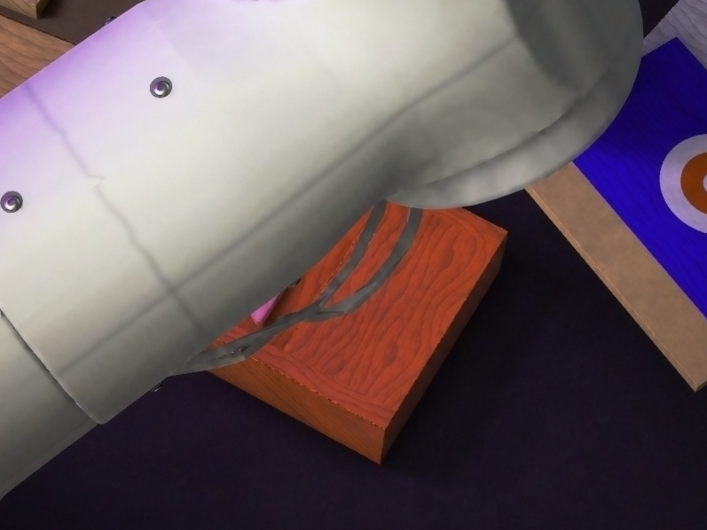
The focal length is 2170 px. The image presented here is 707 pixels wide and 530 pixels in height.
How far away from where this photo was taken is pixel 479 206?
1.19 m

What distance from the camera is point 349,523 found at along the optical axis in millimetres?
1096

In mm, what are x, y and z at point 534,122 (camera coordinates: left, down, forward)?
(-50, -40, 601)

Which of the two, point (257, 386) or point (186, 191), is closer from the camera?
point (186, 191)

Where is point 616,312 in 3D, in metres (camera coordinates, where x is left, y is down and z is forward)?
(-0.141, 0.025, 1.161)

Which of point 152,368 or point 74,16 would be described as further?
point 74,16

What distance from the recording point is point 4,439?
57.1cm

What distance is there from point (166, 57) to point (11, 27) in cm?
63.8

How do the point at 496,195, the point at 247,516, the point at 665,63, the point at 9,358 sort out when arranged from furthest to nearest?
the point at 665,63
the point at 247,516
the point at 496,195
the point at 9,358

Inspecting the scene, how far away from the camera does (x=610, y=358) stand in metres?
1.15

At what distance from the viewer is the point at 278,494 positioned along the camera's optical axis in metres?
1.10

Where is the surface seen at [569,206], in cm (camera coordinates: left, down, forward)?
(-11.2, -3.0, 112.4)

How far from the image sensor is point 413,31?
0.57 meters

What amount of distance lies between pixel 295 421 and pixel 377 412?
0.201ft

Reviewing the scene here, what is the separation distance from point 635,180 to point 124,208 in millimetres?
610

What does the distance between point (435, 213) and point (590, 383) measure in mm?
122

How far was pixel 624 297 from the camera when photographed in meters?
1.10

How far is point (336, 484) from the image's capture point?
110.6 centimetres

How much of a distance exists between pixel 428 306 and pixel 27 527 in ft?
0.76

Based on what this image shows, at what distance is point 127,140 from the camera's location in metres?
0.56

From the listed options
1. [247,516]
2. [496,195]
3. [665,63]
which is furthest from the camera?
[665,63]

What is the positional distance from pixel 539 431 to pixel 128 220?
0.59 meters
